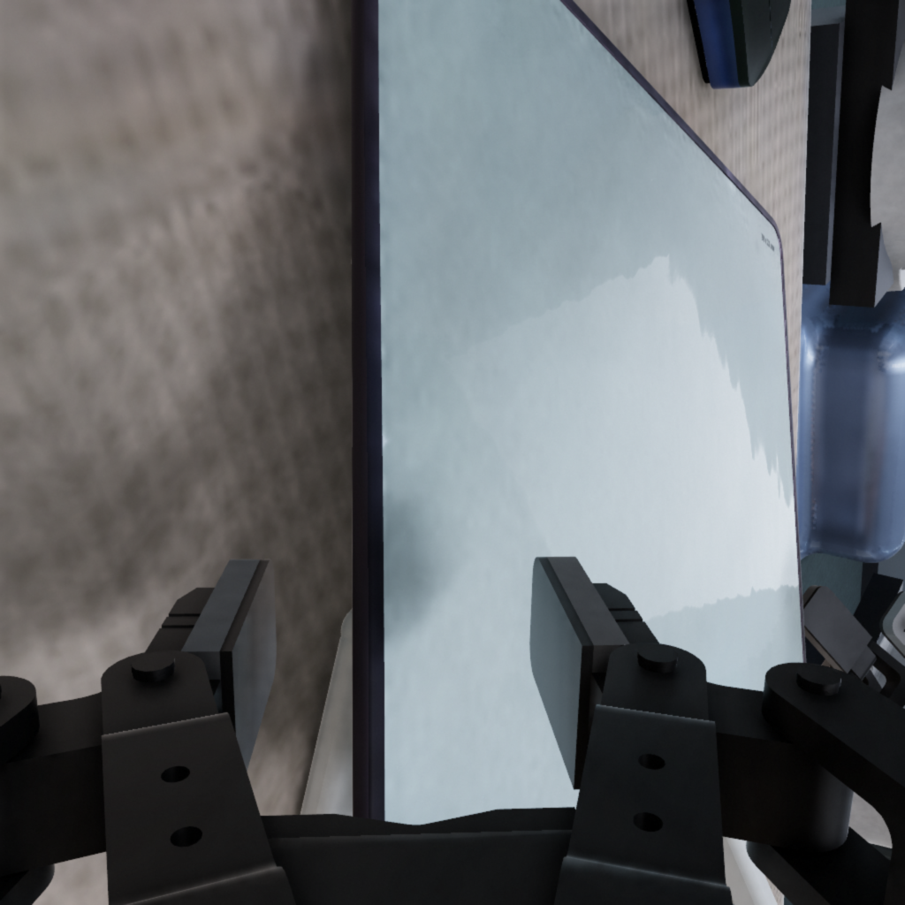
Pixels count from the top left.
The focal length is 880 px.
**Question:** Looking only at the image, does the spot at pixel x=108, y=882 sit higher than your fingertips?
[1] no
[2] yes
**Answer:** 1

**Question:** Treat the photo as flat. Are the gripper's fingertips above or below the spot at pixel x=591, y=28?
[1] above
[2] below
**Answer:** 2

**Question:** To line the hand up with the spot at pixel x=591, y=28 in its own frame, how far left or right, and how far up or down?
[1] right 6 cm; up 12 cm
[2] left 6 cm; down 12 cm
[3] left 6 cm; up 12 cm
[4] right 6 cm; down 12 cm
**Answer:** 1

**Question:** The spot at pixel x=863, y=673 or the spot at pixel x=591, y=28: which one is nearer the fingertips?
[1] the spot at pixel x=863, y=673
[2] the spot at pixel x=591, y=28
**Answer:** 2

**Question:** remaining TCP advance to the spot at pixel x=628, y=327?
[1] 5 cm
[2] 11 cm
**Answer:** 2

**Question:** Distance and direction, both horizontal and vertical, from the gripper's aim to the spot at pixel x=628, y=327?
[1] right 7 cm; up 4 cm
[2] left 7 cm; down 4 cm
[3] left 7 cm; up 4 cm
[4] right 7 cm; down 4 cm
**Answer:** 1

